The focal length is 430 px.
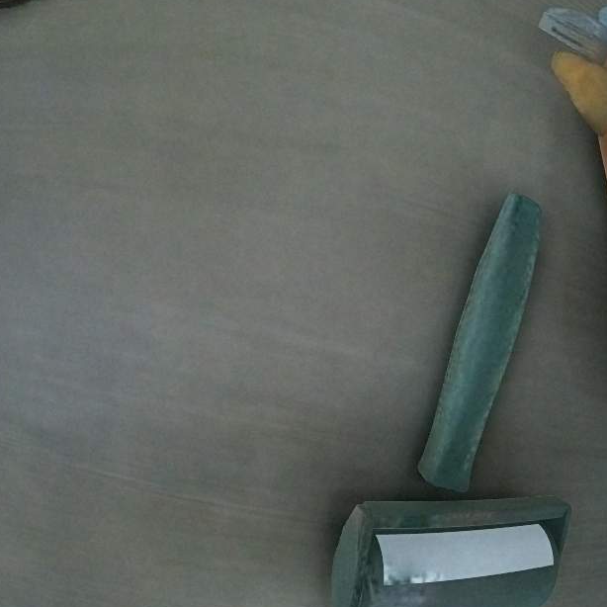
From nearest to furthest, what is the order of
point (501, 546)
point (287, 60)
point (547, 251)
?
point (501, 546) → point (287, 60) → point (547, 251)

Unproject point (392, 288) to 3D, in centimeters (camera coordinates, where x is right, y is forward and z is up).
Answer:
(4.0, 18.8, 0.7)

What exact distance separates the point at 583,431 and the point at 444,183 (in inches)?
6.35

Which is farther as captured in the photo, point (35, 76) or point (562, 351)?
point (562, 351)

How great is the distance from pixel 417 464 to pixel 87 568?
0.177 metres

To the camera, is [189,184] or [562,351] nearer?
[189,184]

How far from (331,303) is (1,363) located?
0.156 meters

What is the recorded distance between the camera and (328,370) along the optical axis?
18.4 centimetres

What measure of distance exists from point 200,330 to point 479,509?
0.474 feet

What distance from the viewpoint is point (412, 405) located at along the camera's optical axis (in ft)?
0.624

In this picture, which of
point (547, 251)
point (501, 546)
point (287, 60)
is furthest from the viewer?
point (547, 251)

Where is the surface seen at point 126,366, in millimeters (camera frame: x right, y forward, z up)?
(-76, 171, -27)

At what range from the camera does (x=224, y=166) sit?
177 millimetres

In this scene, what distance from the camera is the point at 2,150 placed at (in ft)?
0.528

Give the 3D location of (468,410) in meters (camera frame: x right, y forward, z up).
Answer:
(0.072, 0.171, -0.044)

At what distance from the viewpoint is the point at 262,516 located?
18.1 cm

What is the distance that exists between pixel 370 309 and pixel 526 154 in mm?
124

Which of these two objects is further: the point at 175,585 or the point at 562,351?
the point at 562,351

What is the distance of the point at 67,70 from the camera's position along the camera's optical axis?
16.5cm

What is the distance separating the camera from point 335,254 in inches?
7.25

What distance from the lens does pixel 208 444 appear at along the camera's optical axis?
0.580 feet

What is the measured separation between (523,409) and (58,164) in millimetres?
257

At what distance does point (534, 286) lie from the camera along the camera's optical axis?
0.200 metres
